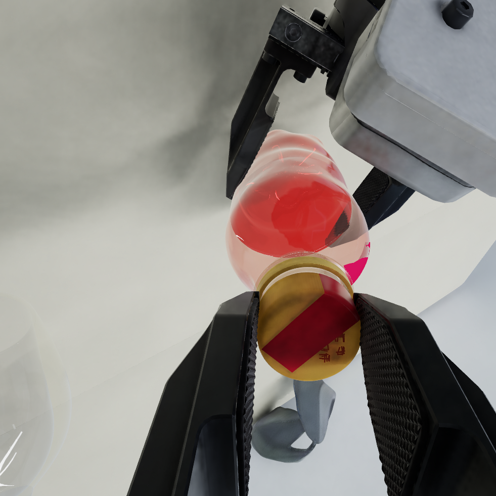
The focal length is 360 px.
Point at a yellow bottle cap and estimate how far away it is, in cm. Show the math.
Location: (320, 316)
Endpoints: (306, 381), (312, 272)
Size in the image = √((312 - 306)² + (381 - 272)²) = 109 px
Physical size ≈ 3.1 cm
Distance = focal length · physical size / size in the image = 360 · 3.1 / 109 = 10.2 cm
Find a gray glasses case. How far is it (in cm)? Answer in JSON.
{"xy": [267, 440], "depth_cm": 59.7}
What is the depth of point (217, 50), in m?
0.175
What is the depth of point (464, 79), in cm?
7.3
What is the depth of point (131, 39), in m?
0.152
